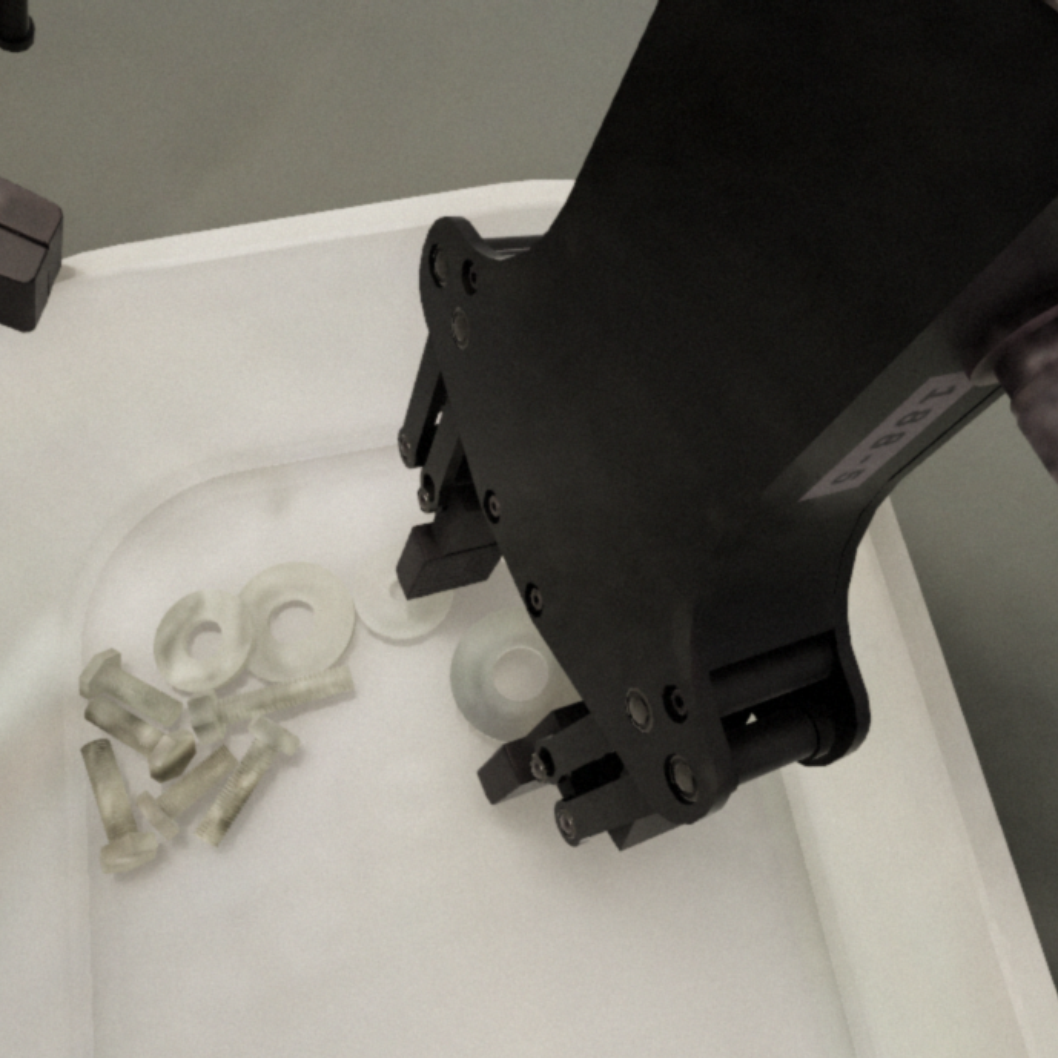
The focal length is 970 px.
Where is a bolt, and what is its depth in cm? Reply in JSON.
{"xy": [211, 730], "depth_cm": 19.1}
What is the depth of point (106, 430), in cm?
19.3
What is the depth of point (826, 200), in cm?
7.8
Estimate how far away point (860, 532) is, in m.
0.115
